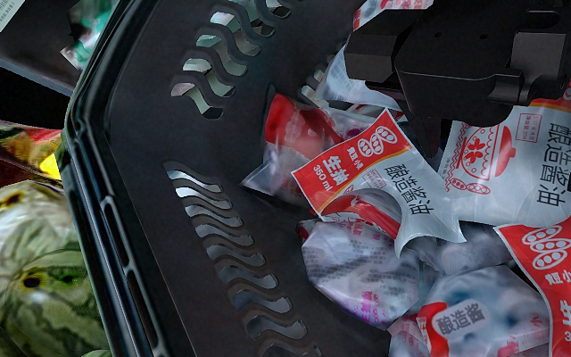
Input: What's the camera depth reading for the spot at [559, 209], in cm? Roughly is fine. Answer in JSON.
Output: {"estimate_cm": 28}
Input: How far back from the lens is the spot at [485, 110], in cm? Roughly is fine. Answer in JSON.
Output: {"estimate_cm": 18}
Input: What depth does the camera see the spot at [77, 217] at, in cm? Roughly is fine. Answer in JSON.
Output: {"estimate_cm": 28}
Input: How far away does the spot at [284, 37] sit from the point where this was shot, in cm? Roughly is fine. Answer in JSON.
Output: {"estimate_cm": 42}
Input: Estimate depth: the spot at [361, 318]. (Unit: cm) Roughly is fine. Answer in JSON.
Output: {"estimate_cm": 30}
